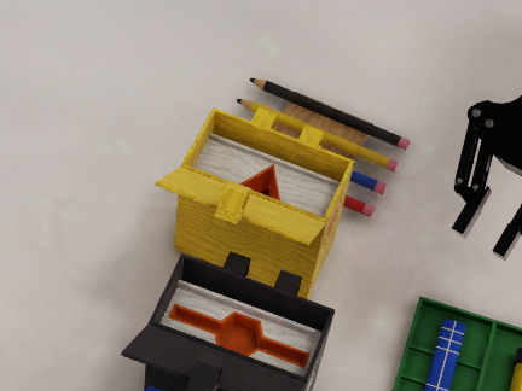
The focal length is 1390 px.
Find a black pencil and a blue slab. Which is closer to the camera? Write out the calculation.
Black pencil: pixel (296, 99), depth ≈ 104.3 cm
Blue slab: pixel (439, 375), depth ≈ 92.7 cm
Comparison: 92.7 < 104.3
Closer: blue slab
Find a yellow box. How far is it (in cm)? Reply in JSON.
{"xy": [235, 169], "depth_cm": 92.5}
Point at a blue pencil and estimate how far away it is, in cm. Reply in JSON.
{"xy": [359, 180], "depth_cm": 100.5}
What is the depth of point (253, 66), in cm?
107.8
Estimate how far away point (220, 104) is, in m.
1.055
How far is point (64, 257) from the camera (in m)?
0.969
